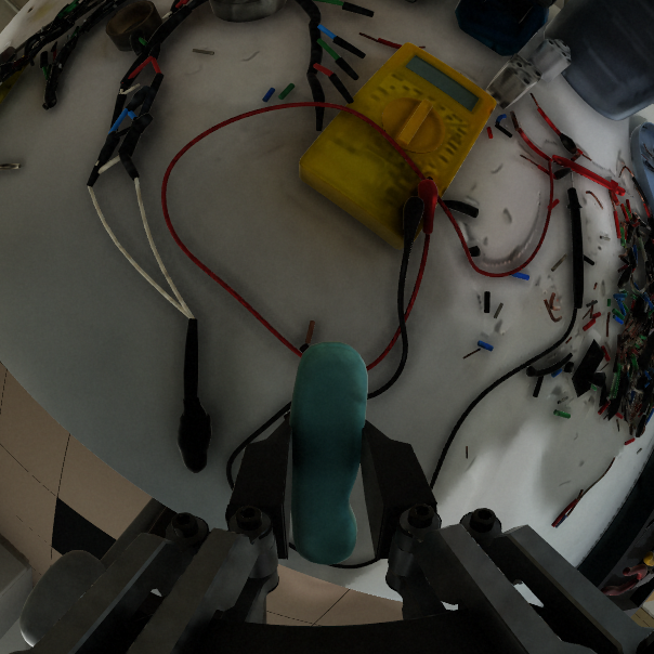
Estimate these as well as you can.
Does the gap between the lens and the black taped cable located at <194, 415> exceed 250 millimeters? no
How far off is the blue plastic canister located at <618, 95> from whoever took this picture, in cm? about 15.3 centimeters
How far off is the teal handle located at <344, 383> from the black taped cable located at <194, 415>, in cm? about 10.7 centimeters
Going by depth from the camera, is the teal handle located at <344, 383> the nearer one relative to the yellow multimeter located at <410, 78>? yes
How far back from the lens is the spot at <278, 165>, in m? about 0.180 meters
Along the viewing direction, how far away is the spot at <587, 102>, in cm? about 18.6 centimeters
